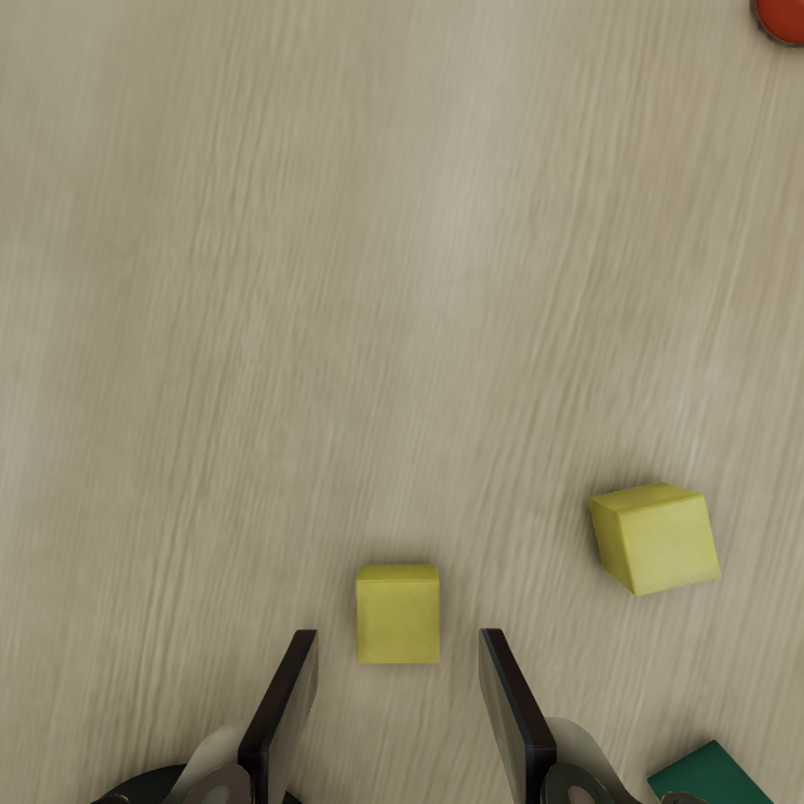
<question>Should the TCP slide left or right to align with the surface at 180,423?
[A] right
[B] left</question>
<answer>B</answer>
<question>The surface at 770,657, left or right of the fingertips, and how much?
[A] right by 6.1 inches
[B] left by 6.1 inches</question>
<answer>A</answer>
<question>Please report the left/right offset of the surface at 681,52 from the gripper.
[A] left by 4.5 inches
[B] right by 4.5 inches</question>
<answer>B</answer>
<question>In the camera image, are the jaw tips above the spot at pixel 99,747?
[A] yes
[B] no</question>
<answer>A</answer>
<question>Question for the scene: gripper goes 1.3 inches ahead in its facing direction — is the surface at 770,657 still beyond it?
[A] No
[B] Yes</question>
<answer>A</answer>
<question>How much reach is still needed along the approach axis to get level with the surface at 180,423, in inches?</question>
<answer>0.5 inches</answer>
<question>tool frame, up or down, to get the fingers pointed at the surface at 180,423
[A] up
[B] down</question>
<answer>A</answer>
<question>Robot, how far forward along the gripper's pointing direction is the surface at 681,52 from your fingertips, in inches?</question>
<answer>0.4 inches</answer>
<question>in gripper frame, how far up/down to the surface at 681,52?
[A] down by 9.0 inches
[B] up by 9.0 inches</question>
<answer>B</answer>
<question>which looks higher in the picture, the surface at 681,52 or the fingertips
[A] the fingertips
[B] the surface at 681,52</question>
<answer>B</answer>
